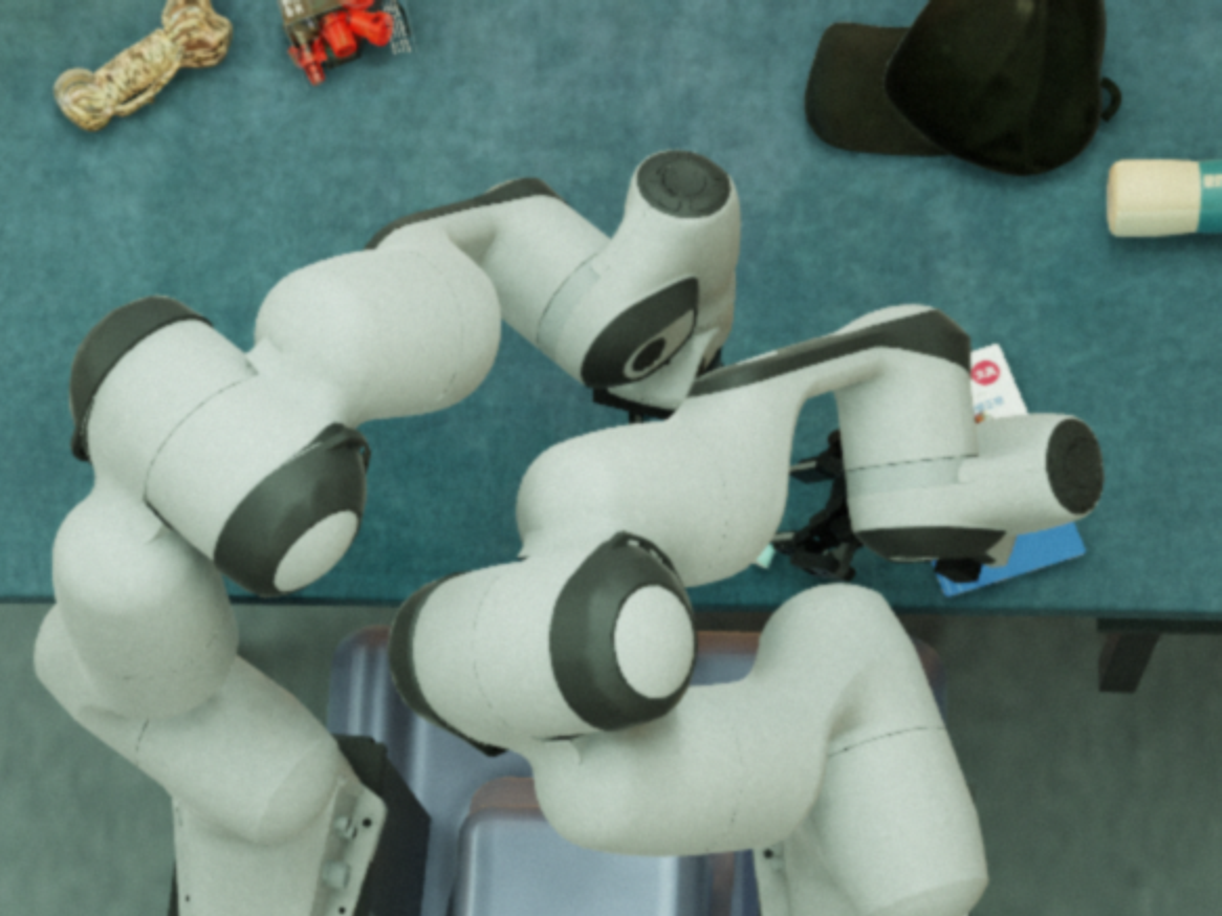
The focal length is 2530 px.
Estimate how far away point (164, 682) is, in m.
1.685
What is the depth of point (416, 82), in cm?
238.4
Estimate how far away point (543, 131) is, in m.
2.348
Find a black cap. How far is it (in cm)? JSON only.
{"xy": [944, 97], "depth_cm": 221.2}
